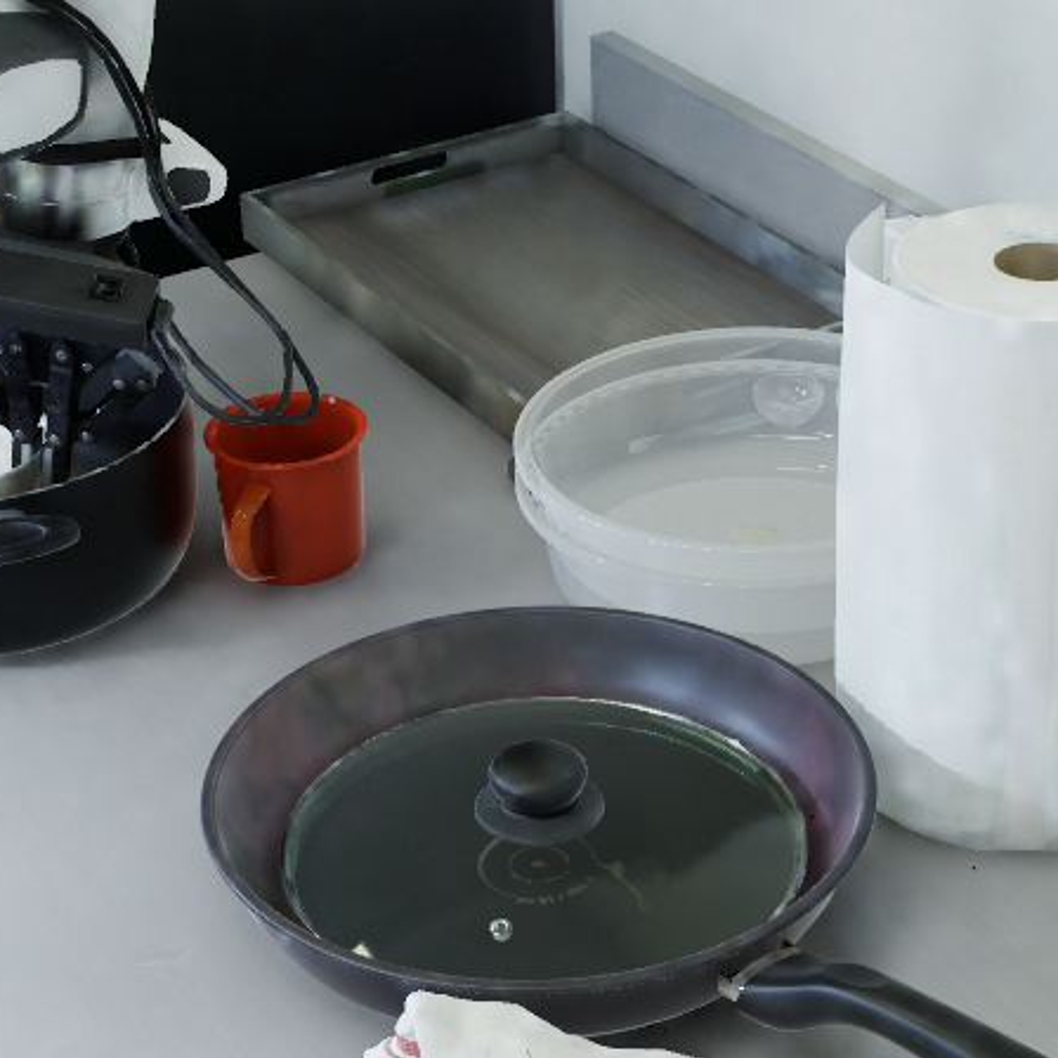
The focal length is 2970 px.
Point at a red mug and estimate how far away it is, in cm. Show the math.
Pixel: (317, 464)
Edges: (219, 507), (361, 479)
Size in the image = √((361 - 219)² + (507 - 479)²) = 145 px
Actual size ≈ 8.0 cm
Depth = focal length × actual size / size in the image = 2970 × 8.0 / 145 = 163.9 cm
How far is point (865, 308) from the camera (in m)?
1.317
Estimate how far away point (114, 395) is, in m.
1.603
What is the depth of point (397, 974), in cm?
125.4
